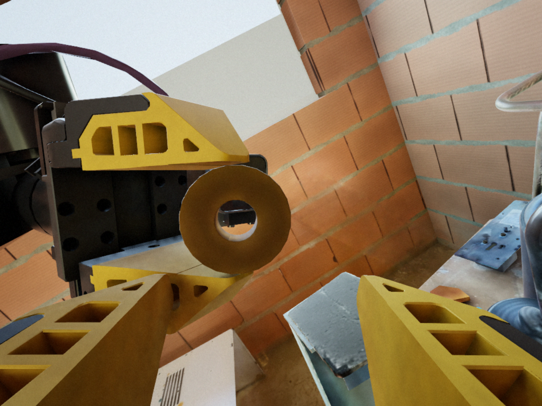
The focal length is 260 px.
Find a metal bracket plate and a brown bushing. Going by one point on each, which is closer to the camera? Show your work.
Metal bracket plate: pixel (502, 245), depth ≈ 44.8 cm
Brown bushing: pixel (202, 219), depth ≈ 8.4 cm
Depths: 8.4 < 44.8
Closer: brown bushing
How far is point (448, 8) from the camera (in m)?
0.822
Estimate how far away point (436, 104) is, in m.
1.045
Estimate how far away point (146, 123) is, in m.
0.092
